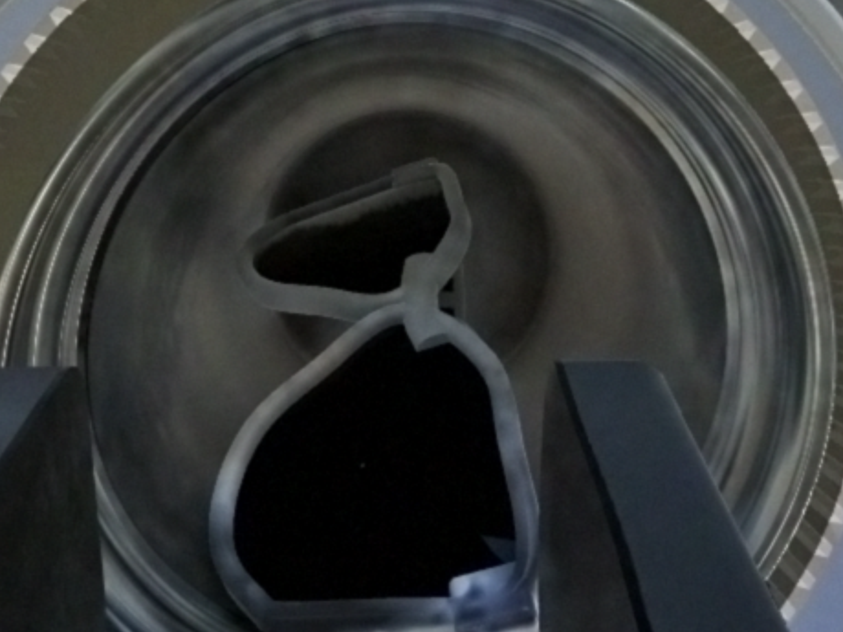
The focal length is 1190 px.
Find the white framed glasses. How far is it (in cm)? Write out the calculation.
Pixel: (387, 383)
Opposite edges: (236, 434), (520, 425)
Size in the image = √((520 − 236)² + (434 − 425)²) = 284 px
Real size ≈ 4.2 cm
Distance = focal length × real size / size in the image = 1190 × 4.2 / 284 = 17.6 cm
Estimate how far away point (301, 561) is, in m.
0.15
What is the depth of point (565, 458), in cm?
6.7
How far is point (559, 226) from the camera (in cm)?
24.4
